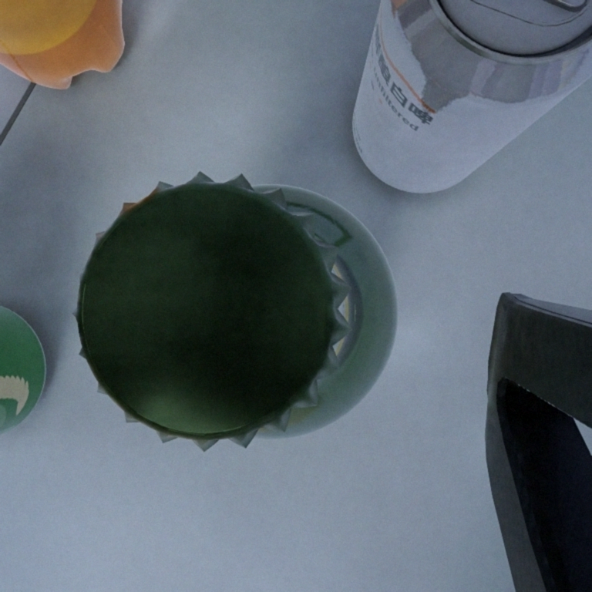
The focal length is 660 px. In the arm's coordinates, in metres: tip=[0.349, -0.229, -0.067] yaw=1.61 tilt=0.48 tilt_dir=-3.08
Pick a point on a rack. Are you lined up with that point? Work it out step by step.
Rack: at (16, 111)
Going straight down, the gripper lands at: (216, 336)
Offset right in the picture ≈ -0.131 m
Offset up in the picture ≈ 0.103 m
Picture right, in the arm's axes = (cos(yaw), sin(yaw)) = (cos(1.61), sin(1.61)) = (-0.039, 0.999)
Picture up, in the arm's axes = (-sin(yaw), cos(yaw)) = (-0.999, -0.039)
Move = offset right * picture right + offset up * picture up = -0.131 * (-0.039, 0.999) + 0.103 * (-0.999, -0.039) = (-0.098, -0.135) m
New position = tip + move = (0.349, -0.229) + (-0.098, -0.135) = (0.251, -0.364) m
Length of the move = sqrt((-0.098)^2 + (-0.135)^2) = 0.167 m
Lined up (within 0.02 m)? 0.167 >= 0.02, so no
